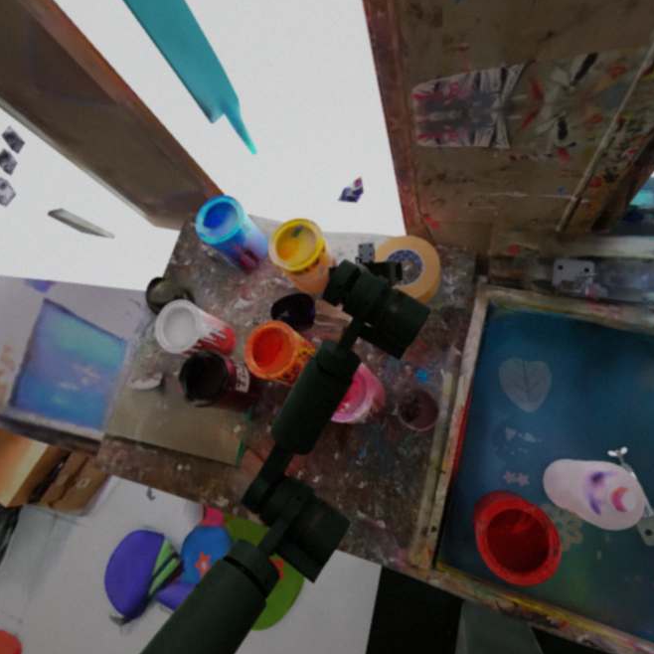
Prompt: How far apart are the blue ink can at pixel [247, 247] and the spot at [458, 492] in real space, point to point (cm)?
Response: 67.1cm.

Prompt: For the log: distance between the red ink can at pixel [534, 539] and the white plastic bottle at pixel [586, 493] (cm)?
Response: 15.9cm.

Prompt: What is the direct line distance between the spot at [615, 299] and the spot at [118, 553] (cm)?
Response: 176.6cm.

Prompt: Out of the red ink can at pixel [534, 539] and the white plastic bottle at pixel [586, 493], which is closer in?
Response: The white plastic bottle.

Prompt: Given the spot at [427, 626] and the spot at [458, 492], return the one farther from the camera.
Response: The spot at [427, 626].

Prompt: camera to the spot at [615, 299] distance pls
In cm, please.
Response: 72.8cm.

Prompt: Can you tell me whether the blue ink can at pixel [247, 247] or the spot at [290, 553] is closer to the camera?
Response: The spot at [290, 553].

